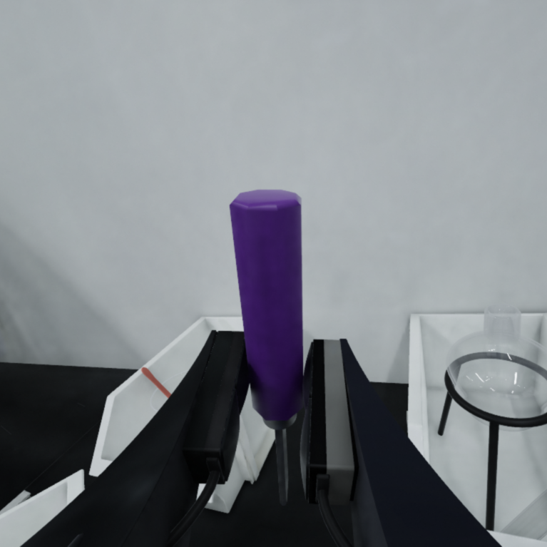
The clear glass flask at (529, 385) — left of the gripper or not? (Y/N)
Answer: N
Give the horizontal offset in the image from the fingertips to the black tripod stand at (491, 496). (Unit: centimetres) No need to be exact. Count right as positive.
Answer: 15
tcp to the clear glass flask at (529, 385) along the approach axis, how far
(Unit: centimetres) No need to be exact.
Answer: 5
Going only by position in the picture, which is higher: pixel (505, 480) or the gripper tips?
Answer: the gripper tips
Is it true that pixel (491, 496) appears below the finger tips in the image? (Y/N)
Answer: Y
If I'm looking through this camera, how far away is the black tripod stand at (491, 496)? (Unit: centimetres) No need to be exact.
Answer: 23
